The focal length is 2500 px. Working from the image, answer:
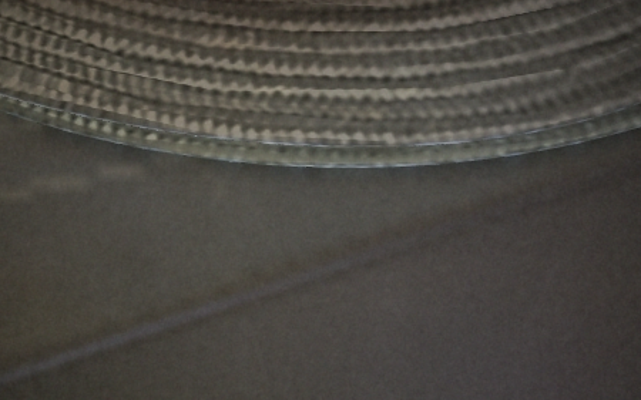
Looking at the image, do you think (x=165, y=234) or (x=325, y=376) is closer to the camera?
(x=165, y=234)

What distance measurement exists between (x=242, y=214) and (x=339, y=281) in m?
0.02

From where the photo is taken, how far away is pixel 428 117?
516mm

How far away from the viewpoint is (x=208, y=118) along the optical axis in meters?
0.52

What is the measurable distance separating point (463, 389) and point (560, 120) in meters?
0.09

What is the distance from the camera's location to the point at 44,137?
51.7 centimetres

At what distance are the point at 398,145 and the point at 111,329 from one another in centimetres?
7.1

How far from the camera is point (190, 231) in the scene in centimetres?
50.5

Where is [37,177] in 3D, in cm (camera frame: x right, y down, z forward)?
(-5.8, -0.5, 51.2)

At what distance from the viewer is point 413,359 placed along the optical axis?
550 millimetres

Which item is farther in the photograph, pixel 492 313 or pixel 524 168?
pixel 492 313

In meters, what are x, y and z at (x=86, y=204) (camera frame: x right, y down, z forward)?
(-0.048, 0.001, 0.508)

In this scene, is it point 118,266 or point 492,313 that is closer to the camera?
point 118,266

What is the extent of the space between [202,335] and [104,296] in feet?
0.07

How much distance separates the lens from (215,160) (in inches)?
20.24

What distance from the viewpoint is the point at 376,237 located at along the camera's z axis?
0.51 meters

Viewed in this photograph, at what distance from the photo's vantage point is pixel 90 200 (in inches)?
20.03
